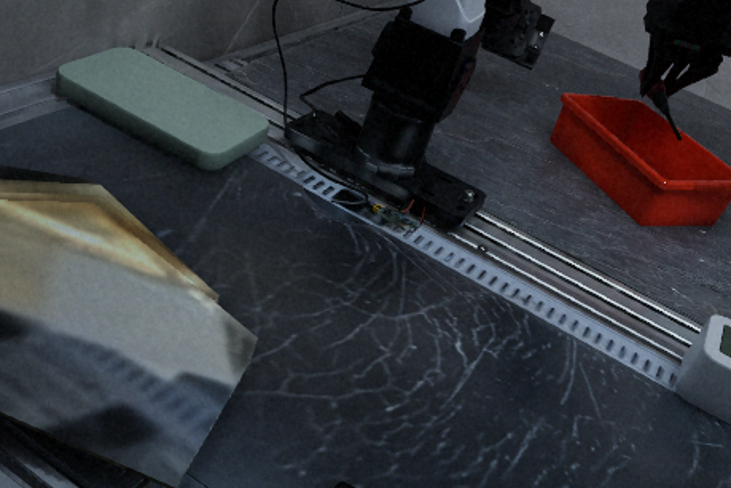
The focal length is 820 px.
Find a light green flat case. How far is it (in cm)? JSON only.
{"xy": [228, 128], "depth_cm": 76.4}
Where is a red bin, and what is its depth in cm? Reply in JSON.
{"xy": [650, 188], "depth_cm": 87.2}
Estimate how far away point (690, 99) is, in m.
1.318
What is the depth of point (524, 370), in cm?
62.4
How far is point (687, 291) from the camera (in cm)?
80.1
